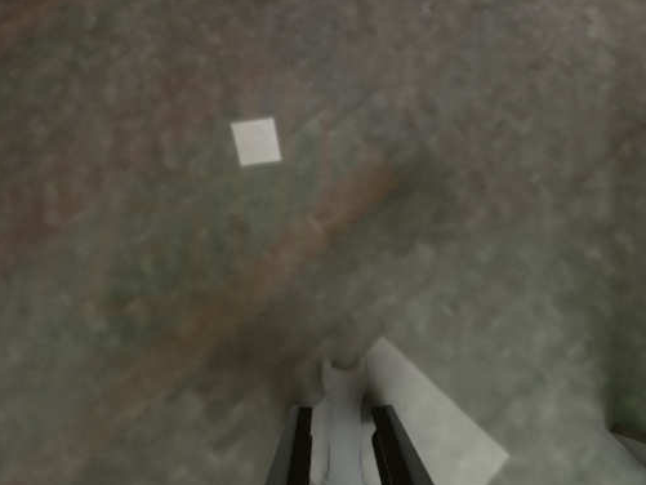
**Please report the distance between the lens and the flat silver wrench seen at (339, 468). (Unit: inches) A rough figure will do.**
7 in

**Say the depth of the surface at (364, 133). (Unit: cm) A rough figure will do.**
24 cm

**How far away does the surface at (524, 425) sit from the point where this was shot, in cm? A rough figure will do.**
20 cm

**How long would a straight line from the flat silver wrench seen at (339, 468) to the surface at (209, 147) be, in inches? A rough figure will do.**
9 in

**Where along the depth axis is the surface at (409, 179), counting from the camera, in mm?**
228 mm

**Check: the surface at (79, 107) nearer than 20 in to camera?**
Yes

